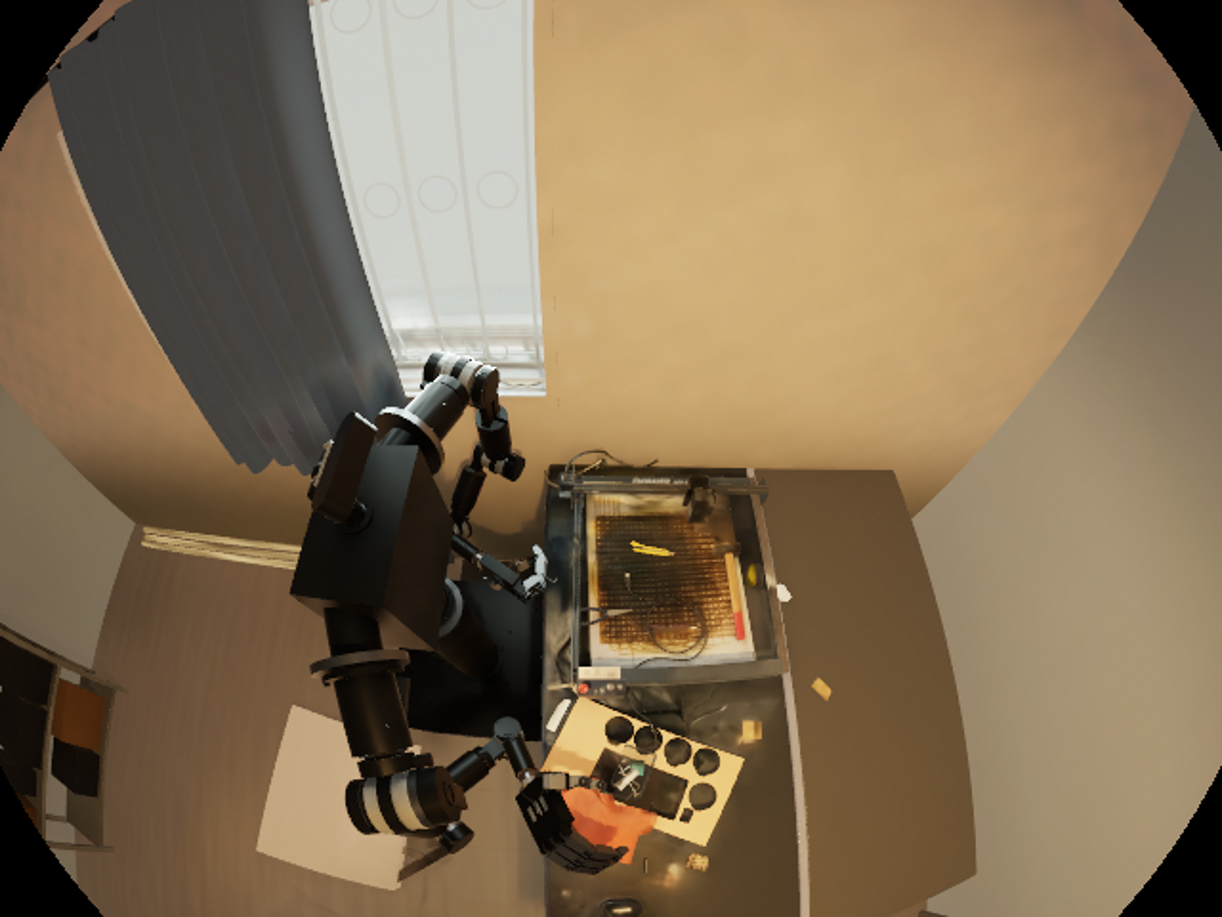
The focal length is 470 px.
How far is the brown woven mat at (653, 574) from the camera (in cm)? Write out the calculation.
Physical size ≈ 43.7 cm
Opposite edges: (588, 577), (740, 571)
Size in pixels = √((740 − 588)² + (577 − 571)²) = 152 px
Depth = focal length × physical size ÷ size in pixels = 470 × 43.7 ÷ 152 = 135.1 cm
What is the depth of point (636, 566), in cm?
129.7
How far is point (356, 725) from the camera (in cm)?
53.4
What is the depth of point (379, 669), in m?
0.579
